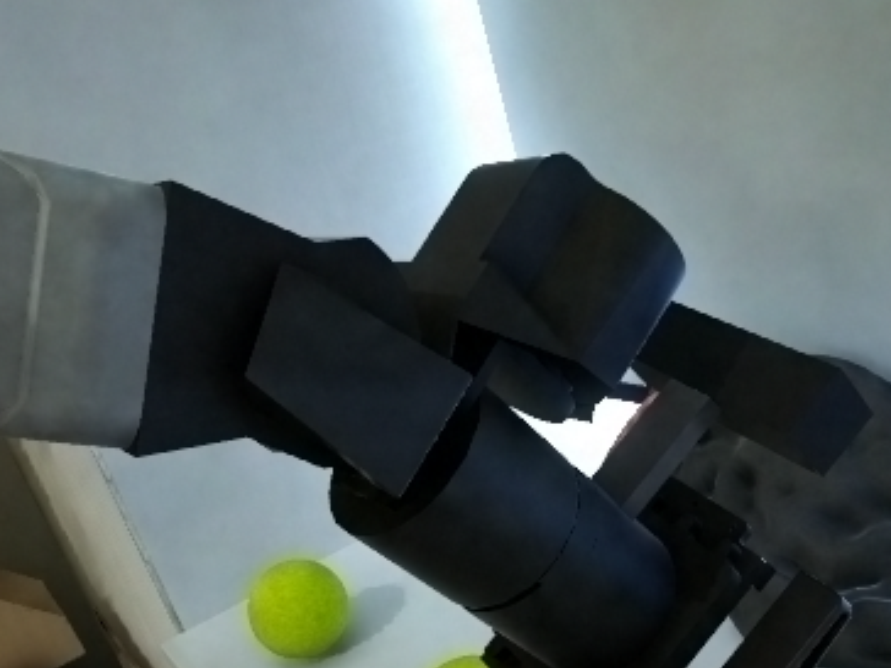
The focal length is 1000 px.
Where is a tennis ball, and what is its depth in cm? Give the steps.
Pixel: (290, 590)
Endpoints: (247, 609), (347, 609)
Apparent span = 347 - 247 = 100 px
Real span ~ 6.4 cm
Distance = focal length * real span / apparent span = 1000 * 6.4 / 100 = 64.0 cm
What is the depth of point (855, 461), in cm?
57.9
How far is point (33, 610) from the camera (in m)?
1.047
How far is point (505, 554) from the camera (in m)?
0.278
